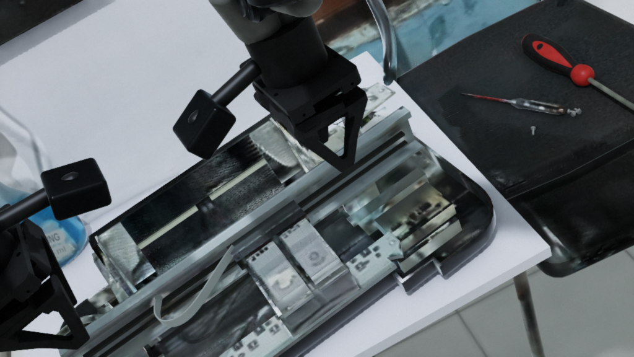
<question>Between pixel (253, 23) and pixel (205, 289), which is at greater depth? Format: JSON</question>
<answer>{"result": "pixel (205, 289)"}</answer>
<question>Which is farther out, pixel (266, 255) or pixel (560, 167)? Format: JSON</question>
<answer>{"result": "pixel (560, 167)"}</answer>
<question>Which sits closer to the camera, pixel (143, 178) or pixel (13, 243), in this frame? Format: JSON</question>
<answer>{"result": "pixel (13, 243)"}</answer>
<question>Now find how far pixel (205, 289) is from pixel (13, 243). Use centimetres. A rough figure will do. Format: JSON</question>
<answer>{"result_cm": 20}</answer>
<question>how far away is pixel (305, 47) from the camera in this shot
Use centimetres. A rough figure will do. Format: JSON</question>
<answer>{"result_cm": 51}</answer>
